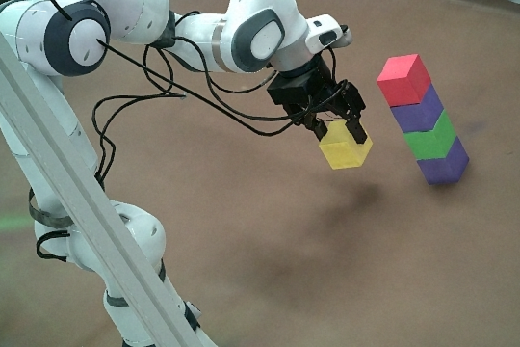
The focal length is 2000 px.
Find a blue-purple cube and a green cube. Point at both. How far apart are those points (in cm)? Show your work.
Blue-purple cube: pixel (440, 175), depth ~ 343.4 cm
Green cube: pixel (442, 140), depth ~ 339.4 cm
Offset in the image plane ~ 6.1 cm
Depth offset = 343.4 - 339.4 = 4.0 cm
Distance = sqrt(offset in the image plane**2 + depth offset**2) = sqrt(6.1**2 + 4.0**2) = 7.3 cm
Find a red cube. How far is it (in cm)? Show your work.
Location: (399, 76)
Edges: (377, 84), (429, 77)
Size in pixels = sqrt((429 - 377)**2 + (84 - 77)**2) = 52 px
Actual size ~ 9.3 cm
Distance from the camera = focal length * actual size / size in pixels = 2000 * 9.3 / 52 = 357.7 cm
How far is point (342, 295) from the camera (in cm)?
332.7
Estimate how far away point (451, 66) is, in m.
3.724
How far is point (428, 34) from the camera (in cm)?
385.2
